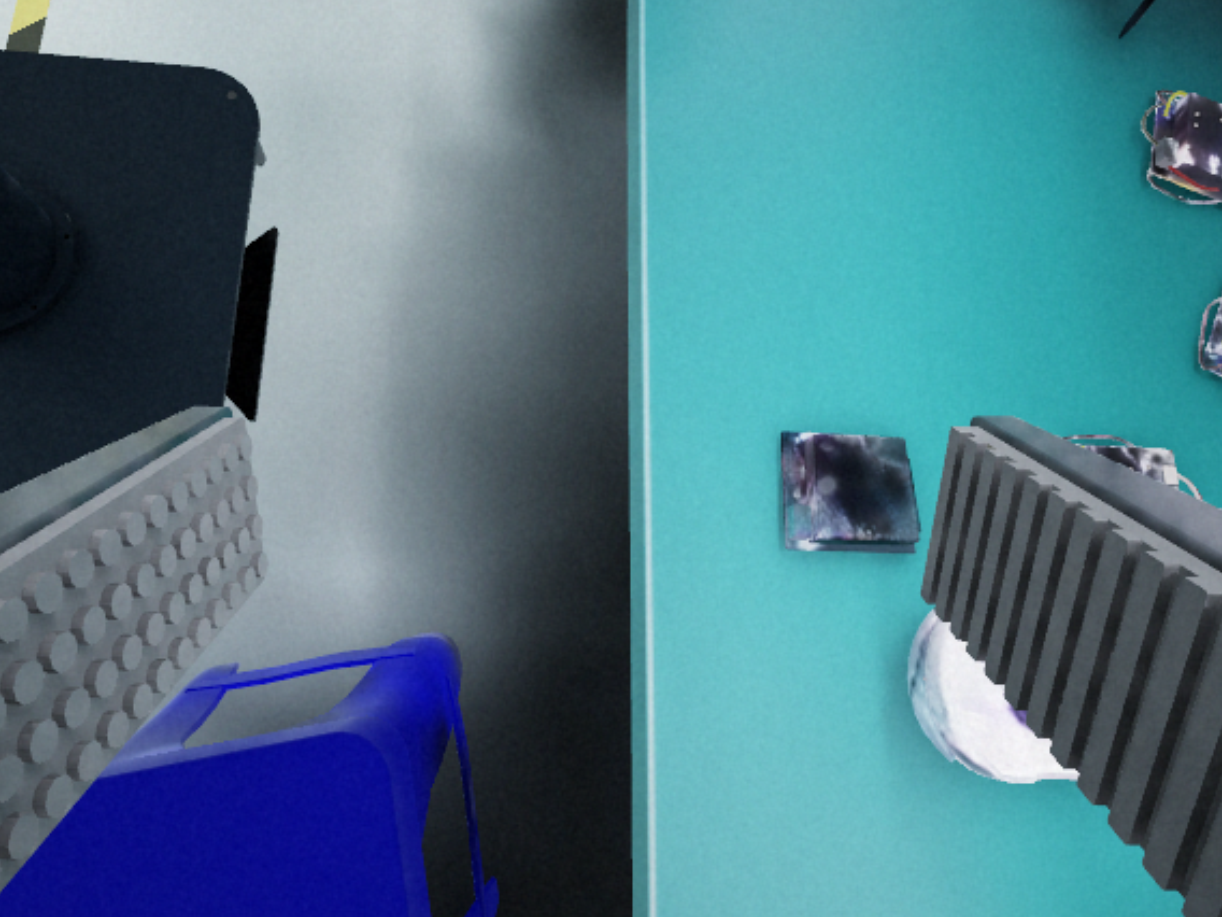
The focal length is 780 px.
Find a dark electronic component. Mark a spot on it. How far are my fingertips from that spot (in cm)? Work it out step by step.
Where the fingertips would meet: at (590, 470), depth ≈ 10.8 cm
Dark electronic component: at (876, 494), depth ≈ 32.1 cm
Forward = object depth - fingertip depth = 32.1 - 10.8 = 21.3 cm
Right of the fingertips ≈ 13.1 cm
Down from the fingertips ≈ 0.8 cm
Total distance = √(forward² + right² + down²) = √(21.3² + 13.1² + 0.8²) = 25.0 cm
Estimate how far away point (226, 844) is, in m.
0.532
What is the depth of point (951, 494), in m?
0.090
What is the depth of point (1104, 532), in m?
0.064
